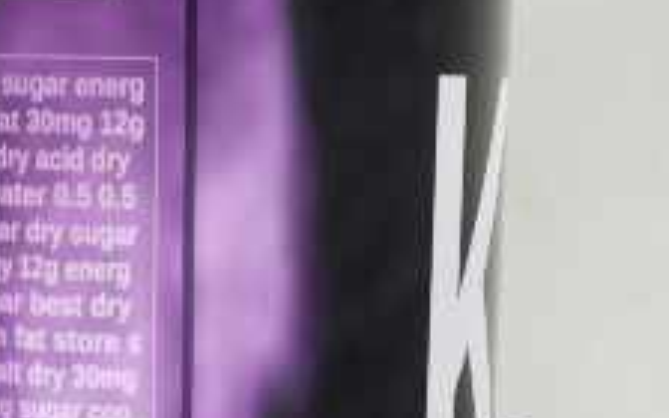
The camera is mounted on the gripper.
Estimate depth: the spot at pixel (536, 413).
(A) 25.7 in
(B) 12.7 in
(B)
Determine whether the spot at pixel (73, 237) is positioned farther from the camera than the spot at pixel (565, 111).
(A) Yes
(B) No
(B)
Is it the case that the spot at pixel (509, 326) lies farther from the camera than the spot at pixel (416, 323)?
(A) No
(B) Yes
(B)
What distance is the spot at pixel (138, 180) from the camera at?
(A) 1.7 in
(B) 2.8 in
(B)
